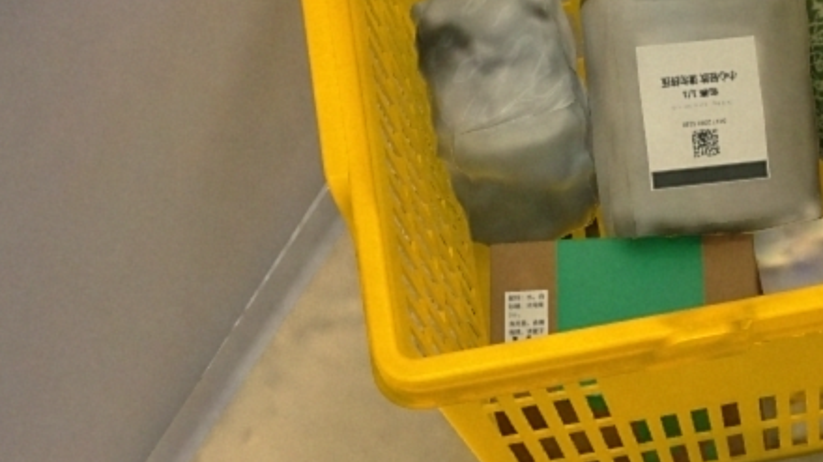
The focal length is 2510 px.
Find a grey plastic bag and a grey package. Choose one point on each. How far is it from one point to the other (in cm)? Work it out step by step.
Grey plastic bag: pixel (466, 28), depth: about 126.7 cm
Grey package: pixel (734, 146), depth: about 122.9 cm
Gap across the image: about 14.7 cm
Depth gap = 126.7 - 122.9 = 3.8 cm
Total distance = sqrt(gap across the image^2 + depth gap^2) = sqrt(14.7^2 + 3.8^2) = 15.2 cm
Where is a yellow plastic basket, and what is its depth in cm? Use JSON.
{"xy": [661, 361], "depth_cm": 108.1}
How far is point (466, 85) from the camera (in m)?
1.252
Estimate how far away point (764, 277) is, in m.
1.251
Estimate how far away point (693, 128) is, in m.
1.224
